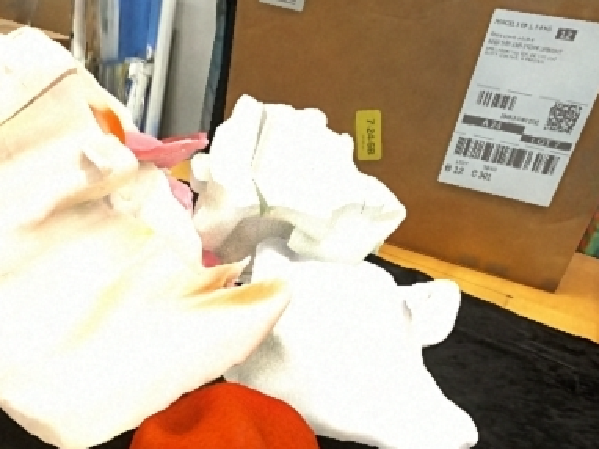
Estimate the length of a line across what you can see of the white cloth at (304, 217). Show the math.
Physical span ≈ 13.4 cm
Edge pixels: (213, 141), (360, 263)
Span in the image = √((360 - 213)² + (263 - 141)²) = 191 px
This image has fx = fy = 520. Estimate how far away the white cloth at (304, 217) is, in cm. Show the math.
Distance = focal length × physical span / span in the image = 520 × 13.4 / 191 = 36.5 cm
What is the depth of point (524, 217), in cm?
51.3
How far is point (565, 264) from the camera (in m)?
0.515
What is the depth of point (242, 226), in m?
0.374
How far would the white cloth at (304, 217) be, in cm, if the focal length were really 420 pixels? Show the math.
Distance = focal length × physical span / span in the image = 420 × 13.4 / 191 = 29.5 cm
